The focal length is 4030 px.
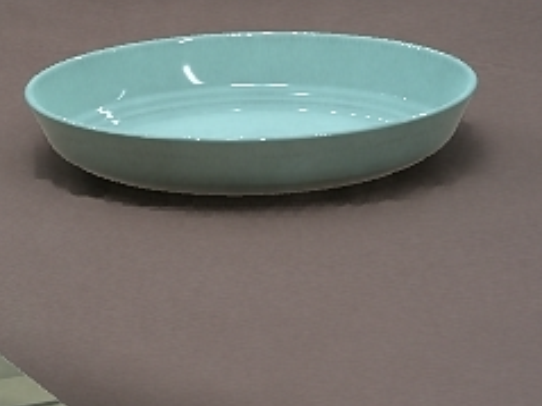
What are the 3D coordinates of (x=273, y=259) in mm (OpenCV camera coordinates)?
(1, 23, 1621)

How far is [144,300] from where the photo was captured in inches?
61.84

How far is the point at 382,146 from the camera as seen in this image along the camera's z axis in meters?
1.703

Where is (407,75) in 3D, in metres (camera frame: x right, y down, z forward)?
(0.062, -0.058, 1.834)

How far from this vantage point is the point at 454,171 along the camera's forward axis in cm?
174.7

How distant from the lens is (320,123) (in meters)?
1.819

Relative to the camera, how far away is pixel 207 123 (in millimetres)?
1824

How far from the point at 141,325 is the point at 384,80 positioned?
0.337m

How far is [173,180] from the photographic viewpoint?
1701 mm

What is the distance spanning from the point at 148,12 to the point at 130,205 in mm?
375

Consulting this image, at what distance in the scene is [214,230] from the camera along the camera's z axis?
166.6 cm

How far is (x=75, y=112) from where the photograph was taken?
1.817m
